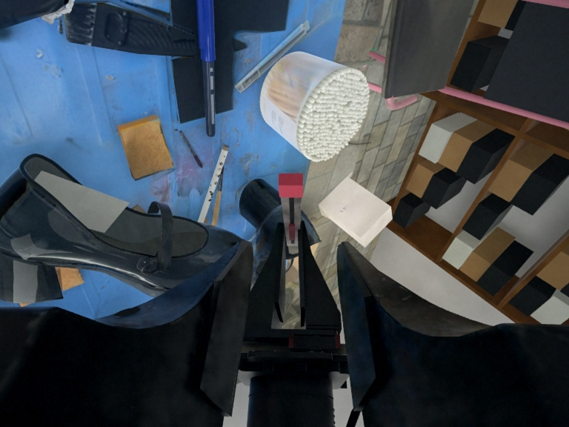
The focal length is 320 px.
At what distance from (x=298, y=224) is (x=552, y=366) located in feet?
0.65

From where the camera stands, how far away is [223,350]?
0.322 feet

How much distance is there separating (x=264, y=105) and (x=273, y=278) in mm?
211

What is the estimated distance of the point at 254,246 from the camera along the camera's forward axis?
0.43 meters

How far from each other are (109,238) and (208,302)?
0.892 ft

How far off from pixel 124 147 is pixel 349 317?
25.8 cm

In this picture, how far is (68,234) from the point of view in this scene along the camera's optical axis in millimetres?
232

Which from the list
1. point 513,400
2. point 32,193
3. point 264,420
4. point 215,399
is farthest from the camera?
point 32,193

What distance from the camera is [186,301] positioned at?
0.272ft

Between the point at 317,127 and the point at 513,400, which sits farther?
the point at 317,127

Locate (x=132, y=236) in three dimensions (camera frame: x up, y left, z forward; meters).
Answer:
(-0.024, 0.158, 0.335)

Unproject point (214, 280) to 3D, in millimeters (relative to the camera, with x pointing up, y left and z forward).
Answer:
(-20, 21, 97)

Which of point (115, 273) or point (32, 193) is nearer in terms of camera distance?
point (32, 193)

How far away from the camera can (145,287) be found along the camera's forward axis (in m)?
0.30

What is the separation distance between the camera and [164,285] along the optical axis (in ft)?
1.01

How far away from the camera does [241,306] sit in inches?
4.95

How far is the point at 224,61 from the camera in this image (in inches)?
11.78
